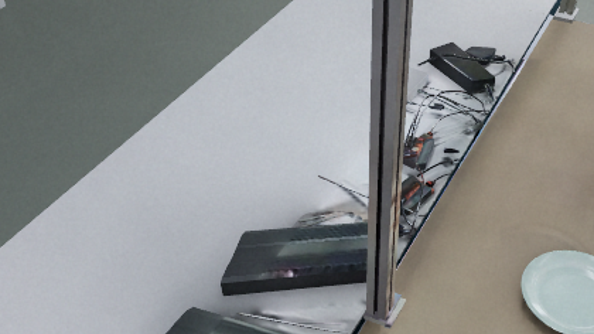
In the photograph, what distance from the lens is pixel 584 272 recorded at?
1263 mm

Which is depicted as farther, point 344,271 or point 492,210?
point 492,210

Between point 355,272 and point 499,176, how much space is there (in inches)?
16.98

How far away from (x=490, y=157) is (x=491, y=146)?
4.1 centimetres

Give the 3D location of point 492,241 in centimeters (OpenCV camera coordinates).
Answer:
(39.1, 14.8, 134.3)

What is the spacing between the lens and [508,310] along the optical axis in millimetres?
1218

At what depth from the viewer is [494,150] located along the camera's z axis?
1545 mm

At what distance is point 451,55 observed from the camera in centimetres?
178.1

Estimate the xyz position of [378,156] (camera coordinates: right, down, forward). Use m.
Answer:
(0.116, -0.015, 0.963)

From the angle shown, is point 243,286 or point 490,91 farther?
point 490,91

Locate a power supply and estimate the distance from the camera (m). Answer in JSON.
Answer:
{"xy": [330, 254], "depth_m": 1.304}

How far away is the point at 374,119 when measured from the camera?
924 millimetres

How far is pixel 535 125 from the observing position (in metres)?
1.60

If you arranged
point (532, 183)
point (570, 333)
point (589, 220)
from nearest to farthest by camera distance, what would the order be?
point (570, 333) < point (589, 220) < point (532, 183)

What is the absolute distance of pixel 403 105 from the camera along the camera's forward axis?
91.7 centimetres

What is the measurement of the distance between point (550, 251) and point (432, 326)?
0.30 m

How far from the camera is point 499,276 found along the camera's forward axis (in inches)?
50.25

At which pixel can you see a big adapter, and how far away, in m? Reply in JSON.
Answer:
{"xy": [456, 71], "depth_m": 1.745}

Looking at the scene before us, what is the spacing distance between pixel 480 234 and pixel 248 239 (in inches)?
18.34
